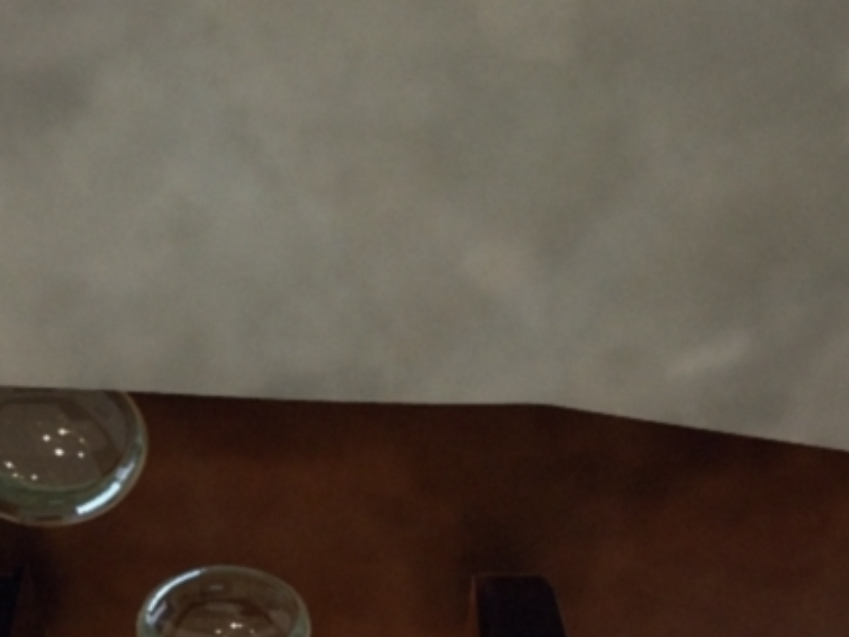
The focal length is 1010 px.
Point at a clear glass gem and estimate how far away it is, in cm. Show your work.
Pixel: (215, 617)
Edge pixels: (136, 630), (310, 630)
Span in pixels = 310 - 136 = 174 px
Actual span ~ 1.8 cm
Depth = focal length * actual span / span in pixels = 1010 * 1.8 / 174 = 10.4 cm
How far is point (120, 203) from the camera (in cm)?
7.3
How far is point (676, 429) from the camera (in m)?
0.096
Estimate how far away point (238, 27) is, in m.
0.070
